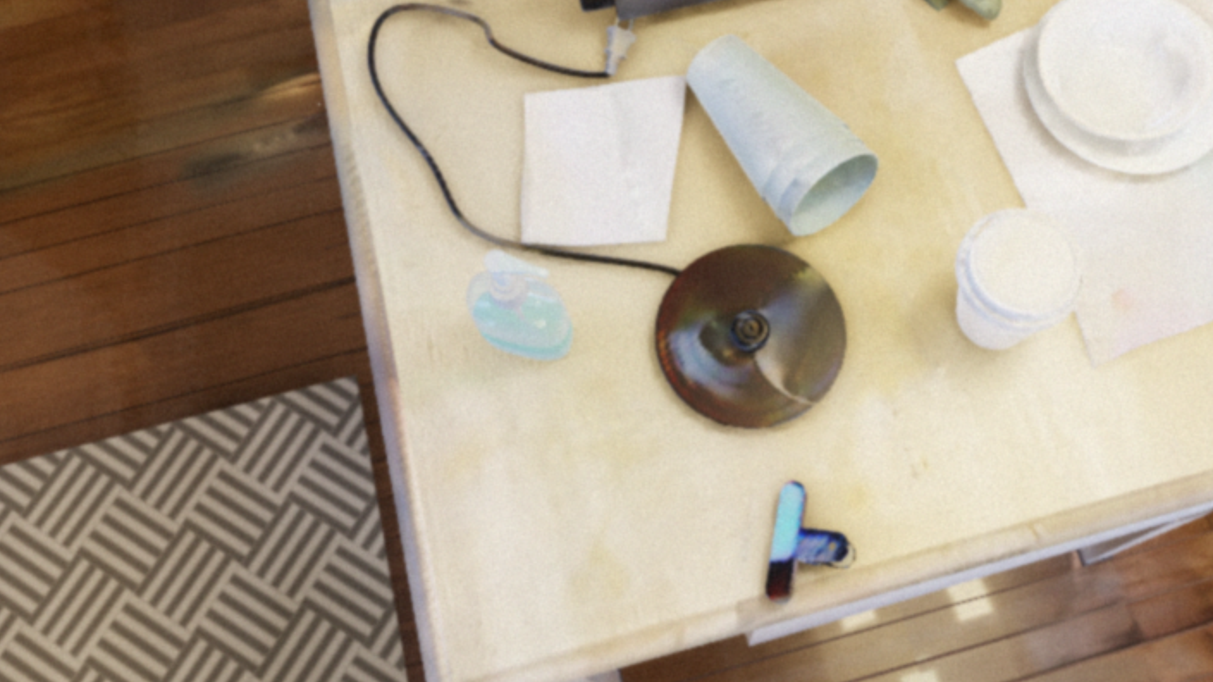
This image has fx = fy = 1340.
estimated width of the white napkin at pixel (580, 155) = 5 inches
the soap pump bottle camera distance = 37 inches
